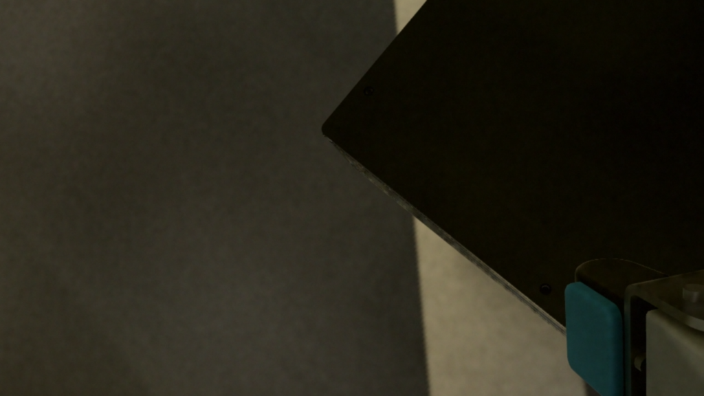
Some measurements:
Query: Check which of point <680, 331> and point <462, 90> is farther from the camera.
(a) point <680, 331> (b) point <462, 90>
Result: b
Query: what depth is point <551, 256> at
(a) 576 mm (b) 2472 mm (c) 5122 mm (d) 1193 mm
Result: a
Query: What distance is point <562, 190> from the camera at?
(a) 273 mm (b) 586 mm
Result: b
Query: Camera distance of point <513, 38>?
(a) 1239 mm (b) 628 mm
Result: b
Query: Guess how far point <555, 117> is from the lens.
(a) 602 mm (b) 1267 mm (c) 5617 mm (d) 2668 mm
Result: a
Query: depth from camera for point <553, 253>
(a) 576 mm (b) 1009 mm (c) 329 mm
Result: a
